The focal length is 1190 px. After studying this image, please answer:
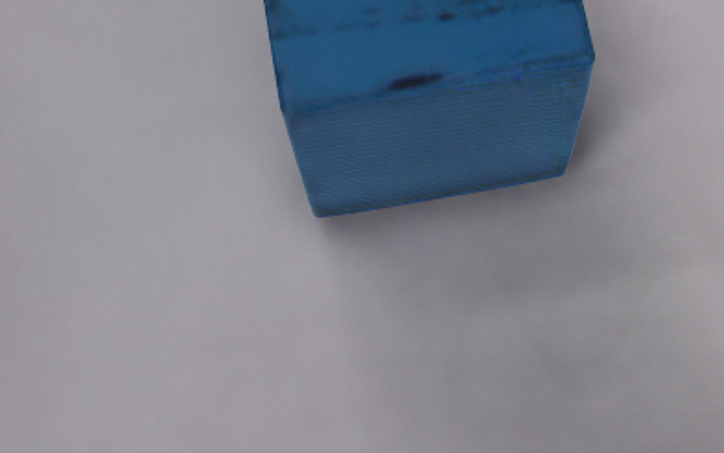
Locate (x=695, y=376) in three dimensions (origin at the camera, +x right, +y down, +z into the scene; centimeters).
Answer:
(6.2, 2.8, 21.6)

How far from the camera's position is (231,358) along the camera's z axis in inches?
8.79

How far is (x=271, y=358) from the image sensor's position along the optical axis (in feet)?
0.73

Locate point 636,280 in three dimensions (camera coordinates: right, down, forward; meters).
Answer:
(0.052, 0.010, 0.223)

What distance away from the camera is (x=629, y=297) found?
22.2 centimetres

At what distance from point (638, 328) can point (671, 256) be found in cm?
1.6

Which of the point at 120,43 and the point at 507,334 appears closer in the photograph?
the point at 507,334

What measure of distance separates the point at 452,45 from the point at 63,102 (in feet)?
0.31

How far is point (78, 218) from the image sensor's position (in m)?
0.23

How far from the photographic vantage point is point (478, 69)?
0.606 ft

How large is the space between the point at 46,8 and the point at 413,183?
8.8 centimetres

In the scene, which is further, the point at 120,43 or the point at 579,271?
the point at 120,43

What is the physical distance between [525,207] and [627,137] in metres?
0.03

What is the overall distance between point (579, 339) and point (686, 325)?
20mm

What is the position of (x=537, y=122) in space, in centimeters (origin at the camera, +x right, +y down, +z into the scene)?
(3.0, -1.8, 20.3)

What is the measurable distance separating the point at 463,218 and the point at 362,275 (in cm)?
2.3

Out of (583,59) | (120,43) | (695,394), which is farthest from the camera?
(120,43)

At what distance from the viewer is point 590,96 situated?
0.24 meters

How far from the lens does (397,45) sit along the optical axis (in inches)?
7.35

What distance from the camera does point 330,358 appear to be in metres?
0.22

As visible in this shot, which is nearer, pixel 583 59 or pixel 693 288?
pixel 583 59

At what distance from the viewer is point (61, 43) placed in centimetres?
24.8

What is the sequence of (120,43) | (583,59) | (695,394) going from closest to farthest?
1. (583,59)
2. (695,394)
3. (120,43)
